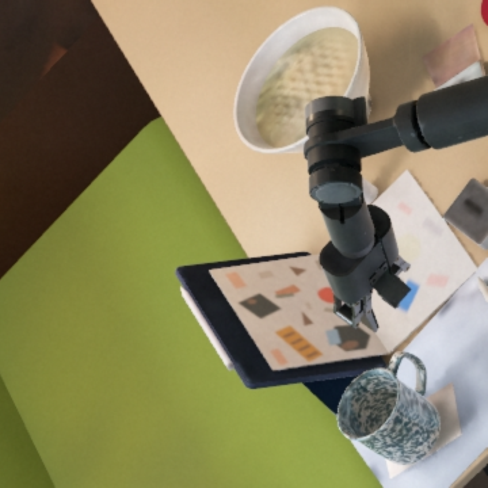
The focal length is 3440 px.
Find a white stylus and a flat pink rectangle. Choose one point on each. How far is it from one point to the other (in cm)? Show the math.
White stylus: pixel (217, 347), depth ≈ 405.6 cm
Flat pink rectangle: pixel (439, 69), depth ≈ 423.8 cm
Offset across the image ≈ 44.0 cm
Depth offset = 423.8 - 405.6 = 18.2 cm
Straight-line distance = √(offset across the image² + depth offset²) = √(44.0² + 18.2²) = 47.6 cm
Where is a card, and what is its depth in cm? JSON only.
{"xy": [446, 410], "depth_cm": 395.3}
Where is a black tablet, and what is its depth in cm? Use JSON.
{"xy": [198, 283], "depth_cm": 416.5}
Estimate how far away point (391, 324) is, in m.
4.082
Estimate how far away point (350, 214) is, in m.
3.598
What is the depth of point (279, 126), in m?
4.280
